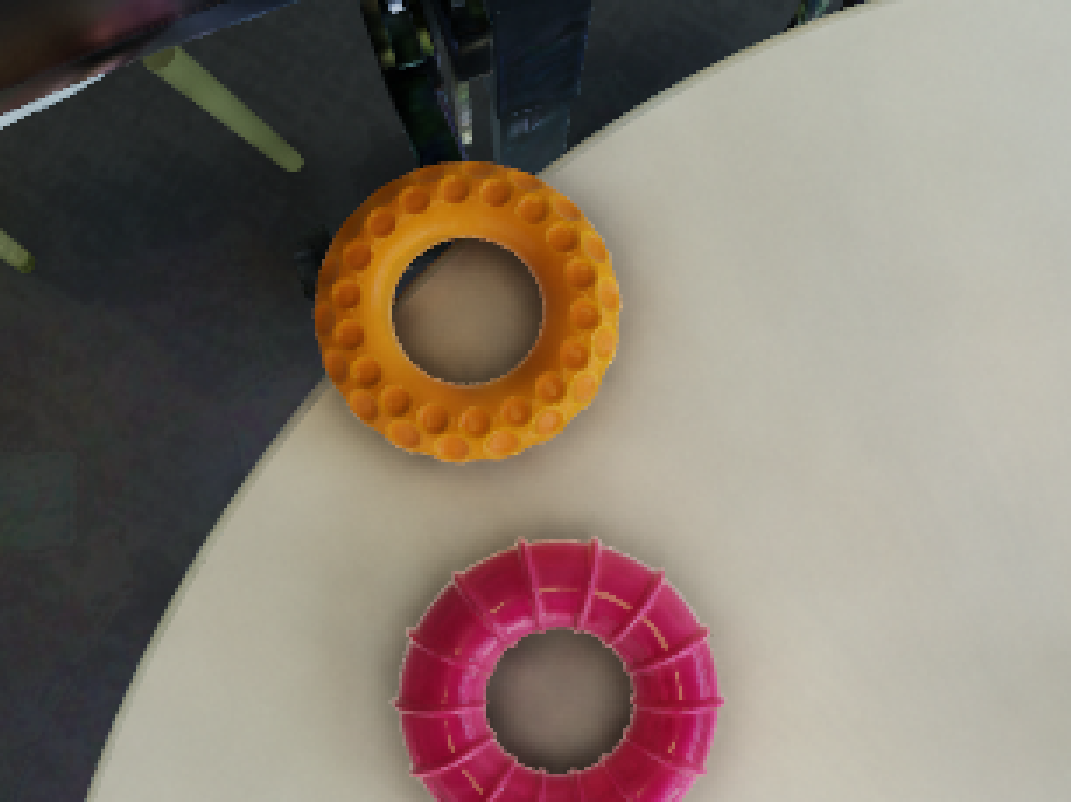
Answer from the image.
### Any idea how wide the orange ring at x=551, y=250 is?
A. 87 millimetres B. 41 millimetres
A. 87 millimetres

